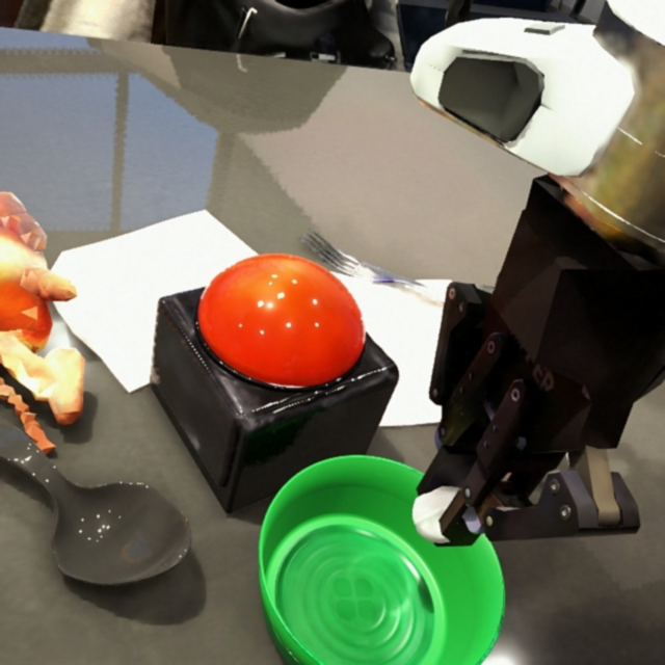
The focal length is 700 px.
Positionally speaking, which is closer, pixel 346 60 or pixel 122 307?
pixel 122 307

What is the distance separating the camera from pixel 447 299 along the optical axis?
326mm

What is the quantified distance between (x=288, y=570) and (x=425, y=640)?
0.077 m

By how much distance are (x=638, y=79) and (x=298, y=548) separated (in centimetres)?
27.8

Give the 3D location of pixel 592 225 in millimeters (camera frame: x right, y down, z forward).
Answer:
(80, -33, 215)

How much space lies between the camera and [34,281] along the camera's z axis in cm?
39.9

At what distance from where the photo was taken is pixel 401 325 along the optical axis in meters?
0.533

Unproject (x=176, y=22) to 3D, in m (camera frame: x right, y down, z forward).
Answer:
(-0.193, -0.383, 0.866)

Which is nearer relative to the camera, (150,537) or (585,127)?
(585,127)

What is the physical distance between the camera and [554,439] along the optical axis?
0.834 feet

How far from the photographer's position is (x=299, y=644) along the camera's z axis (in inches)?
11.33

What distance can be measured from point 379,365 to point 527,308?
148 mm

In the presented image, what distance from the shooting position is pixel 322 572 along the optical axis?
364mm

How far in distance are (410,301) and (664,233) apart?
36.9cm

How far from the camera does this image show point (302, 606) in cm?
34.8

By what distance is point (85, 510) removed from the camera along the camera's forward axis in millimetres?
352

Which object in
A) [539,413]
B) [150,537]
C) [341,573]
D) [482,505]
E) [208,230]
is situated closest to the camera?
[539,413]
